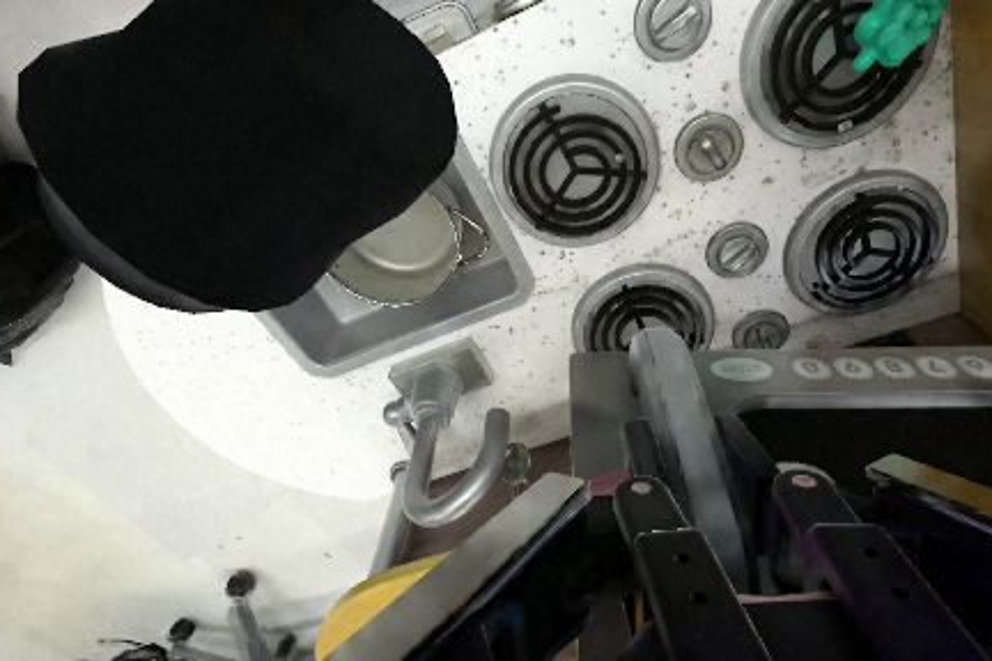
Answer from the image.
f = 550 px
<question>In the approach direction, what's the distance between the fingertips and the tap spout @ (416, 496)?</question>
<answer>8.5 inches</answer>
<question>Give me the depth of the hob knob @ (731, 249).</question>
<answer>18.5 inches</answer>
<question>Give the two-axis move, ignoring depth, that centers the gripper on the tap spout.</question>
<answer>left: 5.5 inches, then down: 5.7 inches</answer>
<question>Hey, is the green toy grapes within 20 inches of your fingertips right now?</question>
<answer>yes</answer>
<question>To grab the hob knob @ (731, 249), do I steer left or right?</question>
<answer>right</answer>
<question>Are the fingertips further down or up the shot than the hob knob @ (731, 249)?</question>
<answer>down</answer>
